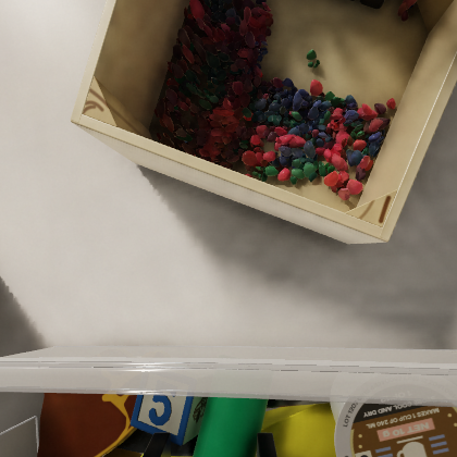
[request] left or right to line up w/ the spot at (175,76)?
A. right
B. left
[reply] B
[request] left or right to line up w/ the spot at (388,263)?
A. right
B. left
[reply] A
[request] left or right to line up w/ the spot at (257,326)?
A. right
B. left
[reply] A
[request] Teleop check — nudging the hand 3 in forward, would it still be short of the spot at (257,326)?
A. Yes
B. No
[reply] B
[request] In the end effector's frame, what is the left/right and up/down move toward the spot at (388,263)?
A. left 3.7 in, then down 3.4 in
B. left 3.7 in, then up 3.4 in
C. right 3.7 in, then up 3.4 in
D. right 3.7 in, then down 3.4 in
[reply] C
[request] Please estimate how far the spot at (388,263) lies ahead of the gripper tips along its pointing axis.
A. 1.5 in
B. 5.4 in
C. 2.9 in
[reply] A
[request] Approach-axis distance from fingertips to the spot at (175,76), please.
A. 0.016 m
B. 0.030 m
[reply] B
